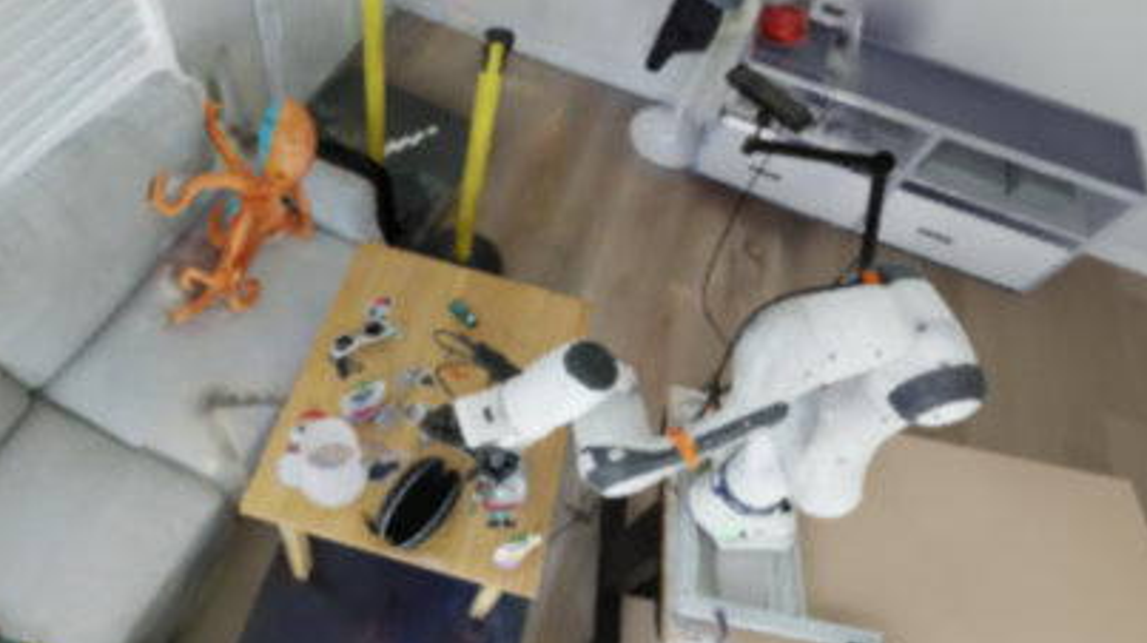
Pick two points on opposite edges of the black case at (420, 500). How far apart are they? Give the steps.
Physical span ~ 15.9 cm
Opposite edges: (384, 537), (452, 469)
Span in pixels = sqrt((452 - 384)**2 + (537 - 469)**2) = 96 px
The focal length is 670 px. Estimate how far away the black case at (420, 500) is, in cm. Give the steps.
Distance from the camera = focal length * physical span / span in pixels = 670 * 15.9 / 96 = 111.0 cm
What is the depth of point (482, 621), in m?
1.545
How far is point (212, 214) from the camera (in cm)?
204.6
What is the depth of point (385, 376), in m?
1.250
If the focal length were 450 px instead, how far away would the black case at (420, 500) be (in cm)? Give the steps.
Distance from the camera = focal length * physical span / span in pixels = 450 * 15.9 / 96 = 74.5 cm
